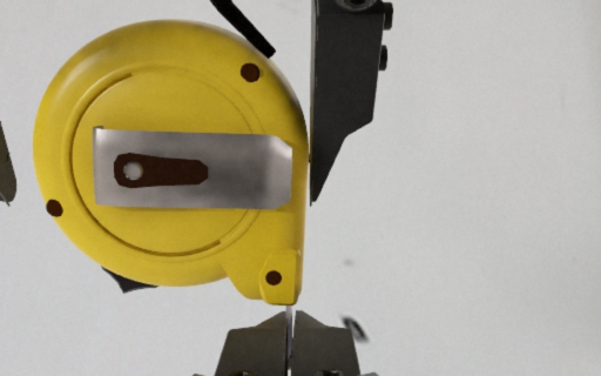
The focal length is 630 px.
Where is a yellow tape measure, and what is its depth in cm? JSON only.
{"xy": [188, 160], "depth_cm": 13.0}
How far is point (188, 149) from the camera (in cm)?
13.1
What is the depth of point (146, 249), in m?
0.14
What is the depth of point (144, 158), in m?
0.13
